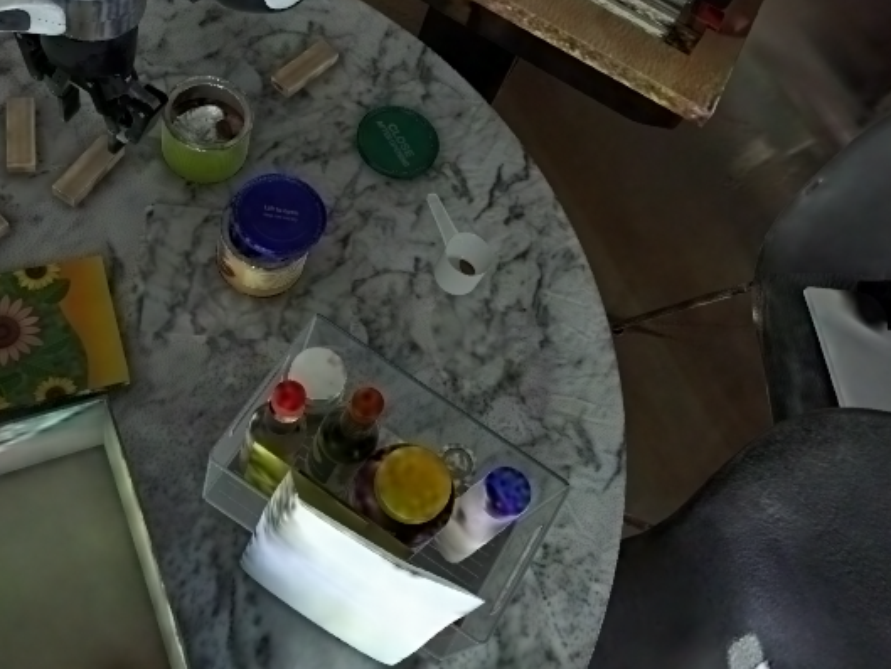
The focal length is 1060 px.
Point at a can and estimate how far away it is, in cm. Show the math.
Position in the image: (187, 155)
Edge pixels: (196, 183), (214, 76)
Apparent span = sqrt((214 - 196)^2 + (183 - 76)^2) = 109 px
Actual span: about 10.5 cm
Depth = focal length * actual span / apparent span = 1060 * 10.5 / 109 = 102.1 cm
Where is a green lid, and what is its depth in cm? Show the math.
Position in the image: (388, 135)
Edge pixels: (357, 129), (437, 155)
Apparent span = sqrt((437 - 357)^2 + (155 - 129)^2) = 84 px
Actual span: about 8.8 cm
Depth = focal length * actual span / apparent span = 1060 * 8.8 / 84 = 111.0 cm
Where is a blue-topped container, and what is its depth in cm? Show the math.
Position in the image: (285, 233)
Edge pixels: (232, 215), (326, 215)
Apparent span = 326 - 232 = 94 px
Actual span: about 8.6 cm
Depth = focal length * actual span / apparent span = 1060 * 8.6 / 94 = 97.0 cm
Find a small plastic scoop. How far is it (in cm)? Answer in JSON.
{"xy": [482, 262], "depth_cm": 104.0}
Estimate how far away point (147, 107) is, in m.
0.862
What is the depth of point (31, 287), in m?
0.943
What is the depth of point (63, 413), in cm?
79.7
